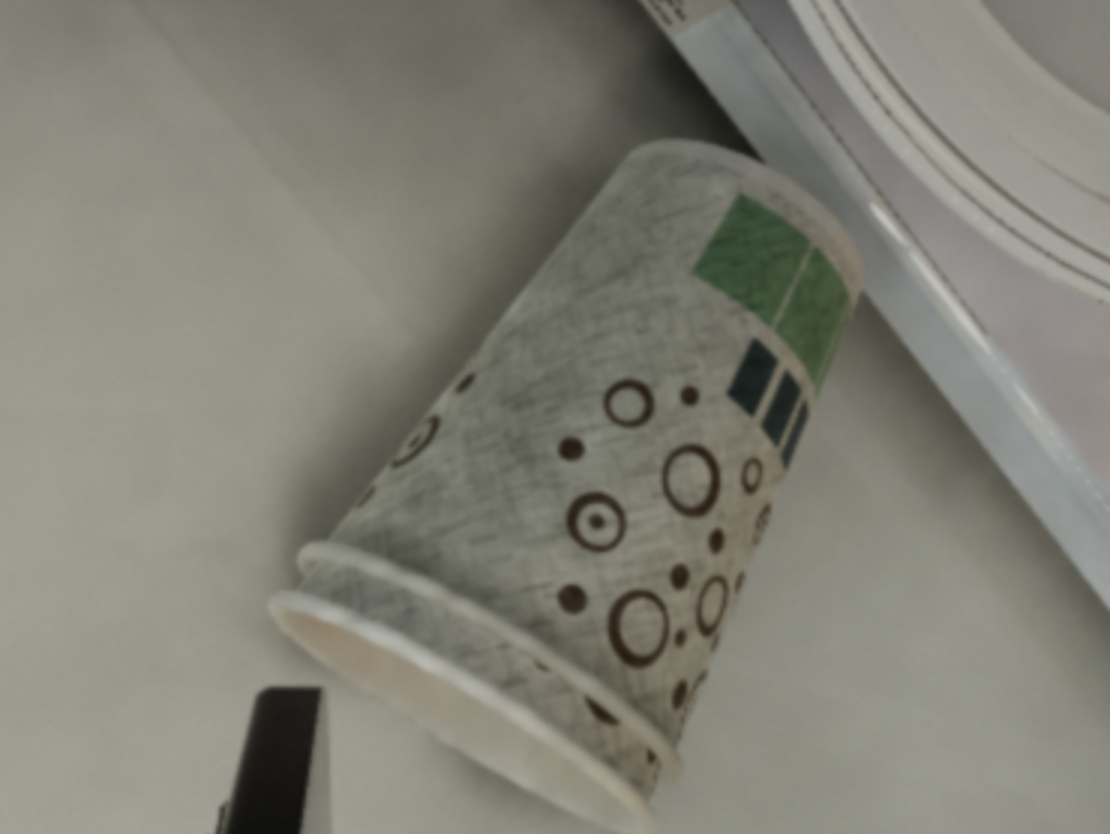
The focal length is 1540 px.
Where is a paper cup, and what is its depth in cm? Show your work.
Location: (457, 670)
Edge pixels: (300, 588), (650, 797)
Apparent span = √((650 - 300)² + (797 - 588)²) = 408 px
Actual span ≈ 7.6 cm
Depth = focal length · actual span / apparent span = 1540 · 7.6 / 408 = 28.7 cm
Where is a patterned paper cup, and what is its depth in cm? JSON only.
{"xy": [607, 412], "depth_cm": 29.0}
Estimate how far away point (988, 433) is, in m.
0.362
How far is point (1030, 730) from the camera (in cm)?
39.6
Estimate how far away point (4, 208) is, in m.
0.326
